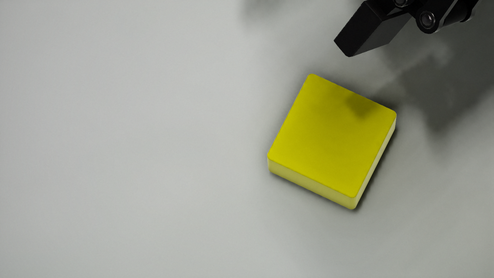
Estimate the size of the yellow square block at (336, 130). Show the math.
Real size ≈ 3.3 cm
Edges: (307, 189), (355, 93)
Size in the image = √((355 − 307)² + (189 − 93)²) = 107 px
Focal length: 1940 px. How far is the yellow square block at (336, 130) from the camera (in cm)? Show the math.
Distance = focal length × real size ÷ size in the image = 1940 × 3.3 ÷ 107 = 59.8 cm
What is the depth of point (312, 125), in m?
0.588
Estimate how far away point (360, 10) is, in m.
0.529
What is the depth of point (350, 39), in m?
0.534
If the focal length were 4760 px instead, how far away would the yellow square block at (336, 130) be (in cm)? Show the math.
Distance = focal length × real size ÷ size in the image = 4760 × 3.3 ÷ 107 = 146.8 cm
